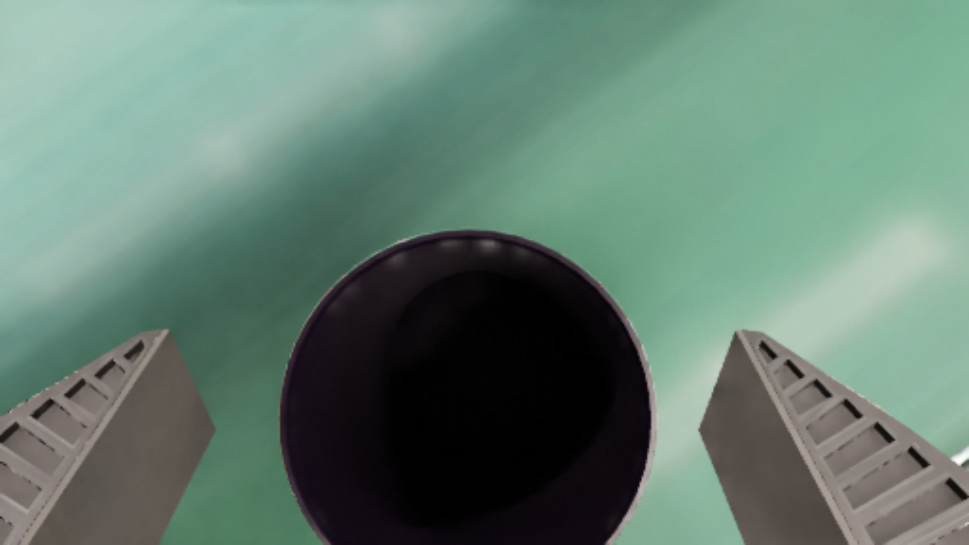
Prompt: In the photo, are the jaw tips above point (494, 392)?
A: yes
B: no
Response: A

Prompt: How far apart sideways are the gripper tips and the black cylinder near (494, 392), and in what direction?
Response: 0.9 cm right

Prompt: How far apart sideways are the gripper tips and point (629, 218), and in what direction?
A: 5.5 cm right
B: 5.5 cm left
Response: A

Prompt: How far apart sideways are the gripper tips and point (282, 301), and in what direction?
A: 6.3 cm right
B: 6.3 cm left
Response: B

